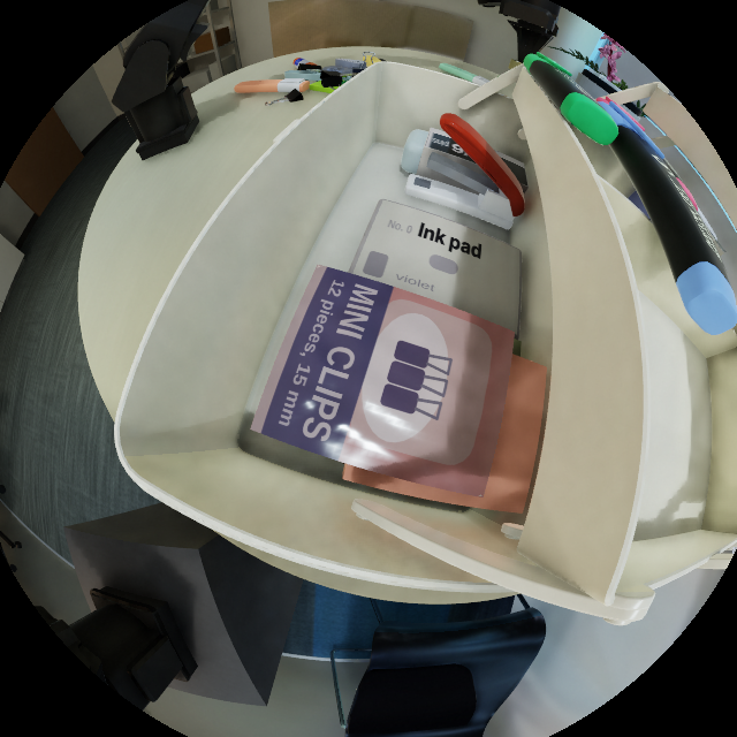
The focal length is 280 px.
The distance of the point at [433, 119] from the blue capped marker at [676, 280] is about 21.8 cm.
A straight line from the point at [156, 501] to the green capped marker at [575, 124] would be 119.9 cm long.
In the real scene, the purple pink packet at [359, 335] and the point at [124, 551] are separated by 19.9 cm, point to point.
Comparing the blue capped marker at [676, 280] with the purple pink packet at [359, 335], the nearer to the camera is the blue capped marker.
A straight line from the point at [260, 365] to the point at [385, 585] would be 13.3 cm long.
